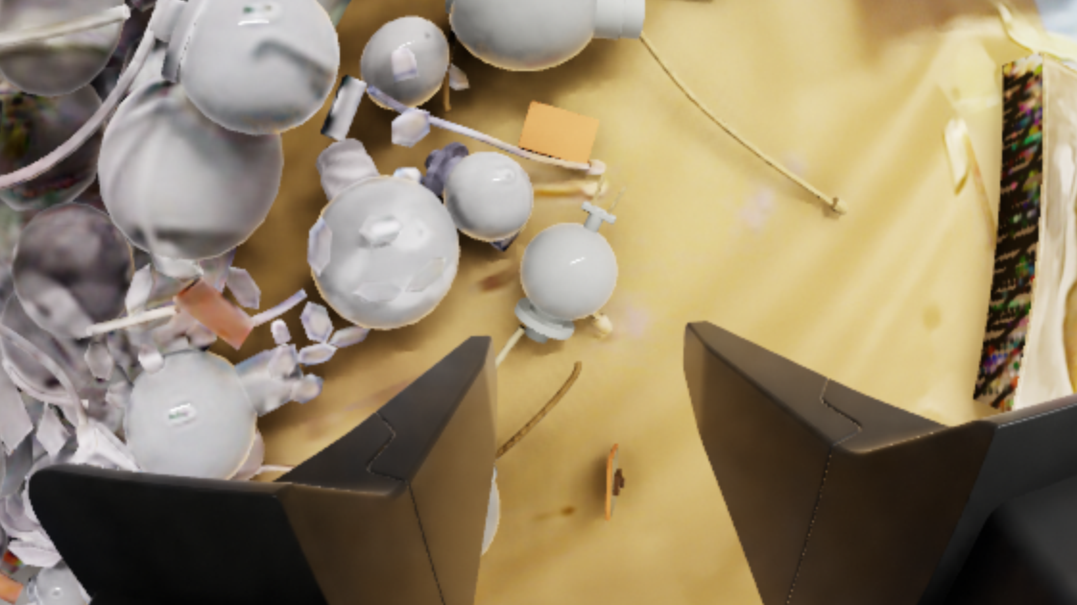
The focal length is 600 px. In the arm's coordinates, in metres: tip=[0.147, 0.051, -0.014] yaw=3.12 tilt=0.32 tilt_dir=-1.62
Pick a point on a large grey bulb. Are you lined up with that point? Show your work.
Large grey bulb: pixel (519, 18)
Spot straight below the gripper: (574, 316)
Error right in the image: about -0.010 m
Error up in the image: about 0.072 m
Image right, in the arm's axes = (cos(yaw), sin(yaw)) = (cos(3.12), sin(3.12)) = (-1.000, 0.022)
Image up, in the arm's axes = (-sin(yaw), cos(yaw)) = (-0.022, -1.000)
Move = error right * image right + error up * image up = -0.010 * (-1.000, 0.022) + 0.072 * (-0.022, -1.000) = (0.008, -0.072) m
Target = tip + move = (0.147, 0.051) + (0.008, -0.072) = (0.155, -0.021) m
Distance to move = sqrt(0.008^2 + (-0.072)^2) = 0.072 m
Lined up (within 0.02 m)? 0.072 >= 0.02, so no
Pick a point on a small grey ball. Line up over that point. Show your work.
Small grey ball: pixel (567, 281)
Spot straight below the gripper: (574, 316)
Error right in the image: about -0.002 m
Error up in the image: about 0.011 m
Image right, in the arm's axes = (cos(yaw), sin(yaw)) = (cos(3.12), sin(3.12)) = (-1.000, 0.022)
Image up, in the arm's axes = (-sin(yaw), cos(yaw)) = (-0.022, -1.000)
Move = error right * image right + error up * image up = -0.002 * (-1.000, 0.022) + 0.011 * (-0.022, -1.000) = (0.002, -0.011) m
Target = tip + move = (0.147, 0.051) + (0.002, -0.011) = (0.149, 0.040) m
Distance to move = sqrt(0.002^2 + (-0.011)^2) = 0.011 m
Lined up already (within 0.02 m)? 0.011 < 0.02, so yes
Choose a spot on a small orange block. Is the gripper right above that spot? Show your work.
Small orange block: pixel (551, 133)
Spot straight below the gripper: (574, 316)
Error right in the image: about -0.003 m
Error up in the image: about 0.049 m
Image right, in the arm's axes = (cos(yaw), sin(yaw)) = (cos(3.12), sin(3.12)) = (-1.000, 0.022)
Image up, in the arm's axes = (-sin(yaw), cos(yaw)) = (-0.022, -1.000)
Move = error right * image right + error up * image up = -0.003 * (-1.000, 0.022) + 0.049 * (-0.022, -1.000) = (0.002, -0.049) m
Target = tip + move = (0.147, 0.051) + (0.002, -0.049) = (0.149, 0.002) m
Distance to move = sqrt(0.002^2 + (-0.049)^2) = 0.049 m
Lined up (within 0.02 m)? 0.049 >= 0.02, so no
